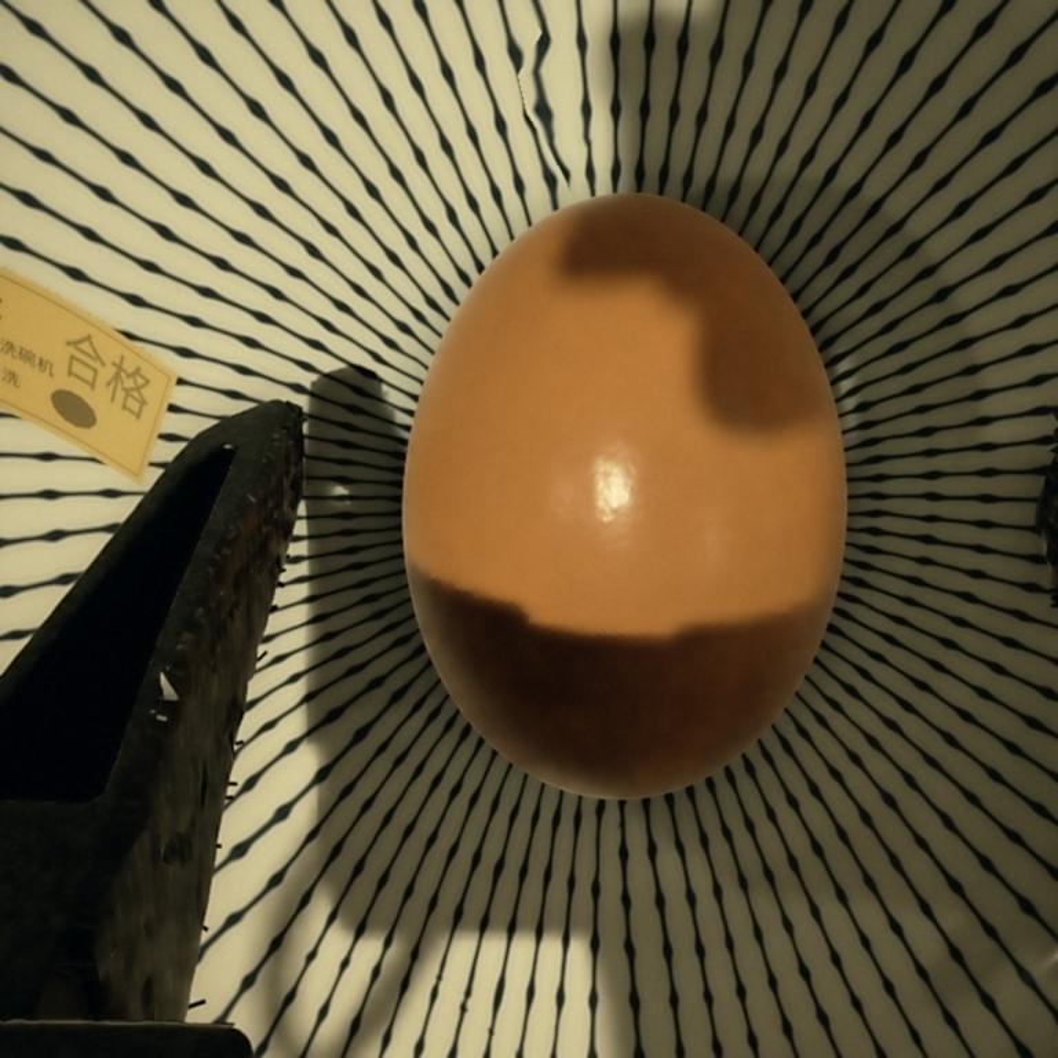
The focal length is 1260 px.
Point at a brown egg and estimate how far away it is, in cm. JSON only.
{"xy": [553, 427], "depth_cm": 10.1}
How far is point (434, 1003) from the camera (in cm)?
15.7
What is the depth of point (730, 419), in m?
0.101
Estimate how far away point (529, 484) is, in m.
0.103
